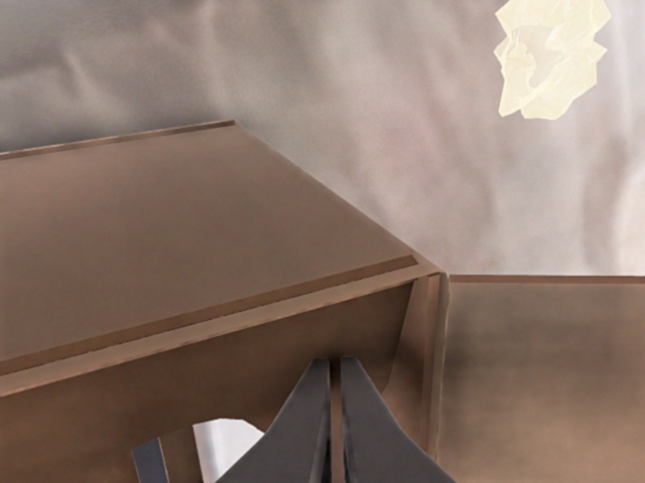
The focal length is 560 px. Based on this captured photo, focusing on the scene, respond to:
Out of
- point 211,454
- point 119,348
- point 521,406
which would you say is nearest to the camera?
point 119,348

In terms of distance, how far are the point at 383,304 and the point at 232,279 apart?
0.029m

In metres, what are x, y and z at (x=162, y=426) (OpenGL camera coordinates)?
(-0.030, -0.034, -0.105)

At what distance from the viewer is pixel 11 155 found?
7.22 inches

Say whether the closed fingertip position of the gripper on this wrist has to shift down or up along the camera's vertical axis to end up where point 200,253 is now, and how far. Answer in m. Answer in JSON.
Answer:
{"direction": "up", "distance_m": 0.026}

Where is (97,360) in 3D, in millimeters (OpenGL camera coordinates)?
(-33, -18, -83)

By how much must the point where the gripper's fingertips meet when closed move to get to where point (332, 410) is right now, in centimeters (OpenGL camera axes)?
(-0.1, -0.9, -1.1)

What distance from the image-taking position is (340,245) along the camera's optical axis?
114 millimetres

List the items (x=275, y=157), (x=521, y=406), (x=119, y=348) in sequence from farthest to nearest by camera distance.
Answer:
(x=275, y=157), (x=521, y=406), (x=119, y=348)

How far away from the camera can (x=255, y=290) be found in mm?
99

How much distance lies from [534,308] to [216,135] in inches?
5.17

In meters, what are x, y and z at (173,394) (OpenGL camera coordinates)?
(-0.026, -0.027, -0.100)

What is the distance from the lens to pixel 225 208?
13.5cm

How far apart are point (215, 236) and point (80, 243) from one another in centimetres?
2.9

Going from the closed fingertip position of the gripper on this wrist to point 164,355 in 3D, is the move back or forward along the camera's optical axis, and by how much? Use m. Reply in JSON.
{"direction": "back", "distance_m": 0.024}

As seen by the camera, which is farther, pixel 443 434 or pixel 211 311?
pixel 443 434

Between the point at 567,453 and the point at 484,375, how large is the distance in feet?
0.090

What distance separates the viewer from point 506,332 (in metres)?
0.105

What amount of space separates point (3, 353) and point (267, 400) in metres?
0.049

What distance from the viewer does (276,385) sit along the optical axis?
112 mm

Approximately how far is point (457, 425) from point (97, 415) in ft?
0.229

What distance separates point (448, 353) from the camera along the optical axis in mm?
109

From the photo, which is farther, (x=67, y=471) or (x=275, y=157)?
(x=275, y=157)

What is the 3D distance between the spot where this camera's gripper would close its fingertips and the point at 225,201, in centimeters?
5.2

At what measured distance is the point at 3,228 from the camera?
0.131 metres

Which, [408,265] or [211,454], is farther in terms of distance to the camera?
[211,454]

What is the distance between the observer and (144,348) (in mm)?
85
